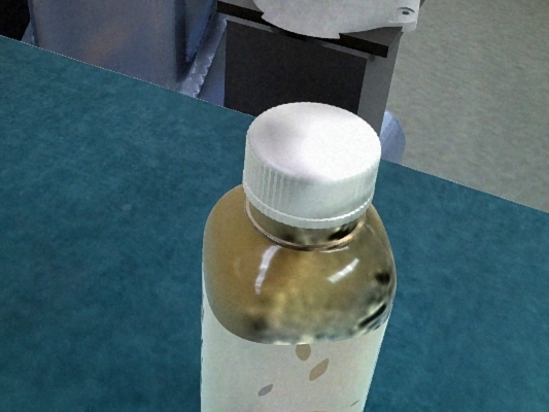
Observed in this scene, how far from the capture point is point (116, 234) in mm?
433

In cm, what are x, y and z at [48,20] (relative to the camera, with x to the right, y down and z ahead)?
(-25.9, -21.4, 81.0)

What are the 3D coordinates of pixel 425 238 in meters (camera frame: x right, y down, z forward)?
(0.097, 0.021, 0.451)

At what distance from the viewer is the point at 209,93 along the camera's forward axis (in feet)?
2.734

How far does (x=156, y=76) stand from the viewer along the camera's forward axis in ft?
2.598

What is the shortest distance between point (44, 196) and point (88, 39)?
1.307 ft

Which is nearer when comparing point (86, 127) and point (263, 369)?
point (263, 369)

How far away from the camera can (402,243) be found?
0.446 m

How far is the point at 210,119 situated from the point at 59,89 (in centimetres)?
12.3

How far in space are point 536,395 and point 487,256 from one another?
0.101 meters

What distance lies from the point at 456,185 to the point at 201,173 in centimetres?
17.9

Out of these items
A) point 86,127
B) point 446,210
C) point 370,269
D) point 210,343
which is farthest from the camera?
point 86,127

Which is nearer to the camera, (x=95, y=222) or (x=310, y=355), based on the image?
(x=310, y=355)

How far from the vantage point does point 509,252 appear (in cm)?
44.7

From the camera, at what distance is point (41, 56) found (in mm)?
584

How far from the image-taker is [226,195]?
24.1 cm

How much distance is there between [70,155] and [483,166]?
1485 millimetres

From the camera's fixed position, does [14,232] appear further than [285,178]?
Yes

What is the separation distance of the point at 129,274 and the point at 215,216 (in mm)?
190

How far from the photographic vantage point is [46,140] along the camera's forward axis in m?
0.498

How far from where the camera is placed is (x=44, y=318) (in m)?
0.380

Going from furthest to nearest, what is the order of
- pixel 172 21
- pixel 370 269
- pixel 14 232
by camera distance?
pixel 172 21 > pixel 14 232 > pixel 370 269

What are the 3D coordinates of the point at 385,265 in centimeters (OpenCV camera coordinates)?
(3.5, 1.9, 22.2)
